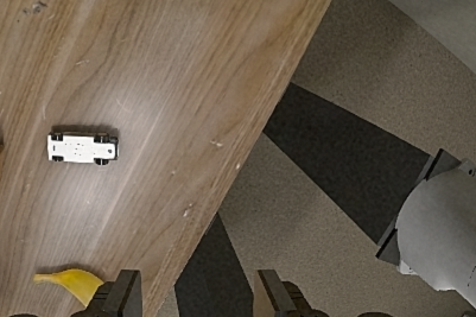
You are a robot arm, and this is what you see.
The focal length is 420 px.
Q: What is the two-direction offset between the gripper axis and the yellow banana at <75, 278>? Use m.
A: 0.133 left, 0.112 down
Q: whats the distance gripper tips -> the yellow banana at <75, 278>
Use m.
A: 0.328
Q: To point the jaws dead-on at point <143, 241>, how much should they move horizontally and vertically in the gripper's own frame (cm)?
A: 5.9 left, 7.5 down
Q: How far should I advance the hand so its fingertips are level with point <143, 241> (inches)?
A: 12.0
